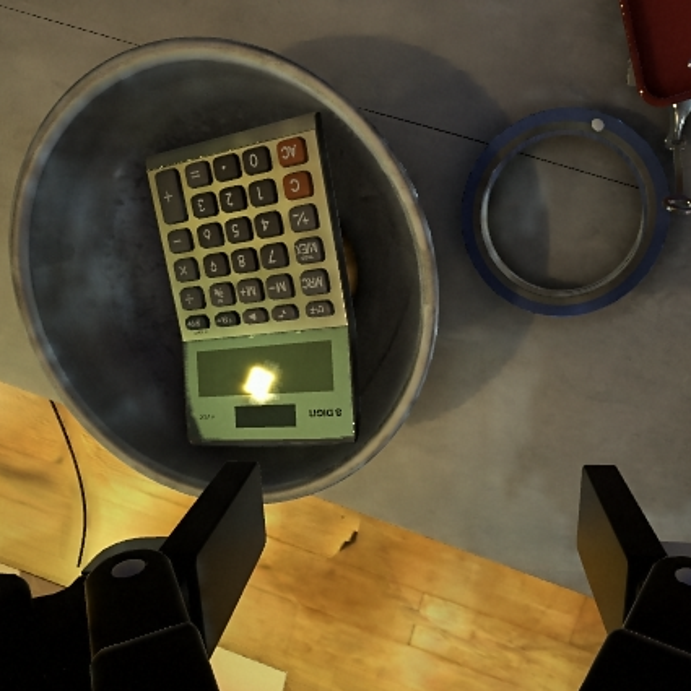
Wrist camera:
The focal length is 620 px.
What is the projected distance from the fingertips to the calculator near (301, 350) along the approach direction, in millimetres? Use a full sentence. Moving straight along its axis, the tool tip reaches the level of the calculator near (301, 350) after 140 millimetres.
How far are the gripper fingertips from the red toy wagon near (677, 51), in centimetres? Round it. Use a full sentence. The red toy wagon near (677, 51) sits 22 centimetres from the gripper's fingertips.
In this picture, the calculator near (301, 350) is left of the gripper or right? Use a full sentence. To line up with the calculator near (301, 350), the gripper must shift left.
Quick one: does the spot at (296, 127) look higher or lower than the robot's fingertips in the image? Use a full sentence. The spot at (296, 127) is higher in the image.
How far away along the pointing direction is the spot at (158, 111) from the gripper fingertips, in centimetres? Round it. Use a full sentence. Measured along the approach axis, the fingertips are short of the spot at (158, 111) by 17 centimetres.
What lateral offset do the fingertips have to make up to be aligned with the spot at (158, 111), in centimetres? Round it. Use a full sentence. The TCP must translate sideways to align with the spot at (158, 111), by 12 centimetres left.
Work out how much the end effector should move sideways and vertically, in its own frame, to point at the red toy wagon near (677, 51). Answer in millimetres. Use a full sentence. The alignment correction needed for the red toy wagon near (677, 51) in the gripper frame is 103 millimetres right and 121 millimetres up.
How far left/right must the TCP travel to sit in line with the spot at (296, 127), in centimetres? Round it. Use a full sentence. The off-center distance of the spot at (296, 127) from the gripper centerline is 6 centimetres left.
